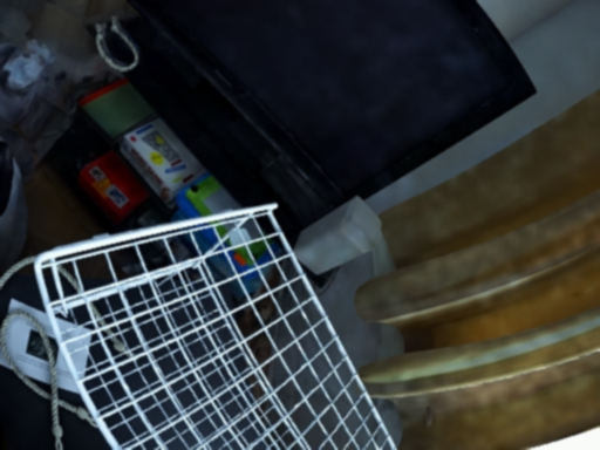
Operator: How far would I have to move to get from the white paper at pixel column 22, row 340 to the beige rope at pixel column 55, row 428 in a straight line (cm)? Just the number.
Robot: 16.3
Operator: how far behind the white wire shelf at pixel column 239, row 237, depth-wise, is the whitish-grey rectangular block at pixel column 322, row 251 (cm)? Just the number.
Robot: 40.9
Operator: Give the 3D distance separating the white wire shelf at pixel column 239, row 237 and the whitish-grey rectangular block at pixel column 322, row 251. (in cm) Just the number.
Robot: 42.8
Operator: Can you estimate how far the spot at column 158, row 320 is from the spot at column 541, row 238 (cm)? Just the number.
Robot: 67.9
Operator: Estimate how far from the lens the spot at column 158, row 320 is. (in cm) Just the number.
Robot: 52.2
